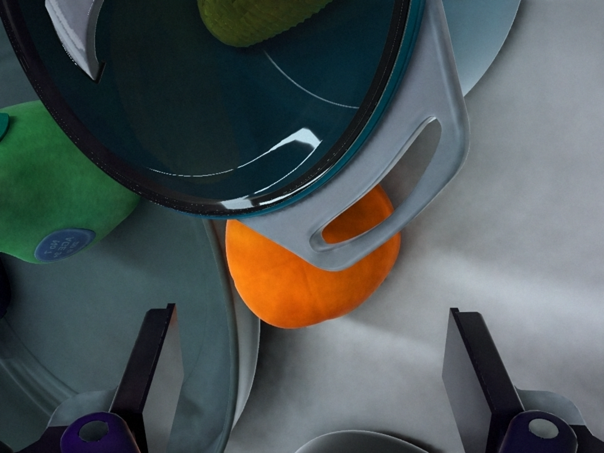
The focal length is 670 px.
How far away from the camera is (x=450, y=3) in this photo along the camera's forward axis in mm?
125

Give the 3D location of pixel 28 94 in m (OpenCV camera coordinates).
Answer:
(-0.122, -0.059, 0.299)

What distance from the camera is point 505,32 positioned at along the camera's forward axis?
17.1 cm

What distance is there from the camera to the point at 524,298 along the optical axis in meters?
0.206

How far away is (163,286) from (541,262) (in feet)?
0.520

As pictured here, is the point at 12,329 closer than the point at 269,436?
No

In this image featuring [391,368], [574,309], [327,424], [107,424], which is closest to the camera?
[107,424]

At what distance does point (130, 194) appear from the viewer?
0.837 feet

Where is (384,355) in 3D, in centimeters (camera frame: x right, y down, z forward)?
(3.0, 4.7, 24.3)

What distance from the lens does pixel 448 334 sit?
16.0 centimetres

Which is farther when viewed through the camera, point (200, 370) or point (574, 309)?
point (200, 370)

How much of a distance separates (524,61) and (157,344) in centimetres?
12.3

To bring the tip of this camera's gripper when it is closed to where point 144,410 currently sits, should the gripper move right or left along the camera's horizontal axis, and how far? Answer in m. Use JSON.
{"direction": "left", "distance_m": 0.033}

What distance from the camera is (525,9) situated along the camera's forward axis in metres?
0.180

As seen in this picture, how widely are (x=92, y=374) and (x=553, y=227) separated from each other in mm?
243

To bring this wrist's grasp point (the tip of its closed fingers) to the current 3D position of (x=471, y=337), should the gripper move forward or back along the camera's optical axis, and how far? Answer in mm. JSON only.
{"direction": "back", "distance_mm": 22}

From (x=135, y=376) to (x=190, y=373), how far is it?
0.546 ft

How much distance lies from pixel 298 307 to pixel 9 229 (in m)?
0.106

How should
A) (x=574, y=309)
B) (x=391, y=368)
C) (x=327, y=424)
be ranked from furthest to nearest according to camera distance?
(x=327, y=424) > (x=391, y=368) > (x=574, y=309)

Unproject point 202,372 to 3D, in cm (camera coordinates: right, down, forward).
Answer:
(-4.3, 6.3, 29.0)

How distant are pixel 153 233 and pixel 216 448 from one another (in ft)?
0.296

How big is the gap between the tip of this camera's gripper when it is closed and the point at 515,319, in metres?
0.076

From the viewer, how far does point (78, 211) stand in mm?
243

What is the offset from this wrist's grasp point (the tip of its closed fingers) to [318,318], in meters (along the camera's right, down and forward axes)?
(0.002, 0.002, 0.032)

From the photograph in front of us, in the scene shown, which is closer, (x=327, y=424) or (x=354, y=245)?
(x=354, y=245)

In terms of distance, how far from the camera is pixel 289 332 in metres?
0.266

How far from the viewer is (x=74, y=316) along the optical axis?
333 mm
